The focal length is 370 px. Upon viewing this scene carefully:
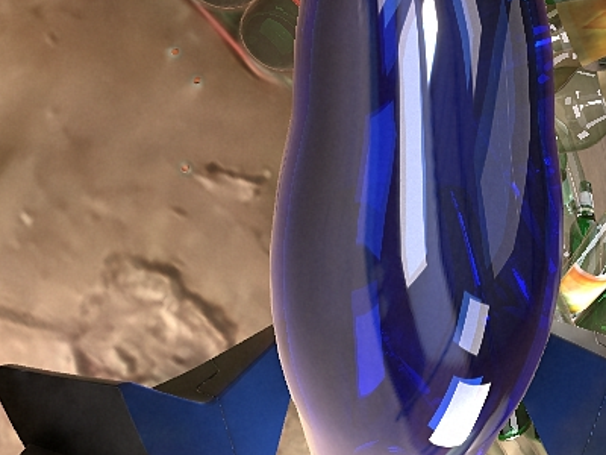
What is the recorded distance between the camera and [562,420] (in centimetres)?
6.0

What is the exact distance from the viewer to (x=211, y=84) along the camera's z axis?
228 mm

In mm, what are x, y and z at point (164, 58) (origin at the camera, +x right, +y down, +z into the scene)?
(-90, -108, 211)

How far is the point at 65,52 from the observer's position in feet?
0.578

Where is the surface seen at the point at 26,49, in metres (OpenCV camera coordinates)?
(-0.166, -0.108, 0.162)

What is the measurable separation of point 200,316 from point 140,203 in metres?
0.073

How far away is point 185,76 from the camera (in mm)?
218

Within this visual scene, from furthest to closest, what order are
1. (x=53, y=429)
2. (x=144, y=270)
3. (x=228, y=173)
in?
(x=228, y=173) → (x=144, y=270) → (x=53, y=429)

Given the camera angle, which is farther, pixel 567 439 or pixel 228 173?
pixel 228 173

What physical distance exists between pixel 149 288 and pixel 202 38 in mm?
166

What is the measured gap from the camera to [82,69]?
18.2cm

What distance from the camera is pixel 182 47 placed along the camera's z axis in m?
0.219

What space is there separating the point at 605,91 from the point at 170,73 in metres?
0.284

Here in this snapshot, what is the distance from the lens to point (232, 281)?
22.0 cm

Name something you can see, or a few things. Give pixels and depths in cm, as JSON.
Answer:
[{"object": "blue bottle", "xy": [446, 65], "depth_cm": 3.5}, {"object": "clear bottle", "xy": [605, 257], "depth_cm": 31.8}]

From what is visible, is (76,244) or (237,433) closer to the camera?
(237,433)

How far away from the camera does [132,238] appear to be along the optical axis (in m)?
0.191

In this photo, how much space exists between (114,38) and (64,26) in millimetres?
35
